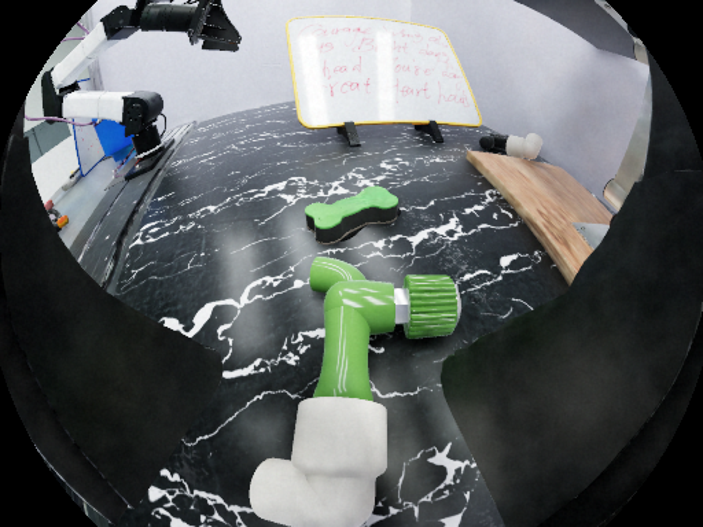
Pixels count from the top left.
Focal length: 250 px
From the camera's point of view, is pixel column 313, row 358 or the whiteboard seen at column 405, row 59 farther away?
The whiteboard seen at column 405, row 59.
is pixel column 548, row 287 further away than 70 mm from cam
Yes.
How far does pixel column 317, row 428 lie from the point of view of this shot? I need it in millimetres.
74 mm.
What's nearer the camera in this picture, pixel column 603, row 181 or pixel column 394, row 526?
Pixel column 394, row 526.
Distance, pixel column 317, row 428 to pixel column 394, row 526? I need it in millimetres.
69 mm.
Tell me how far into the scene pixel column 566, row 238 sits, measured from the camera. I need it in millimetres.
185 mm.
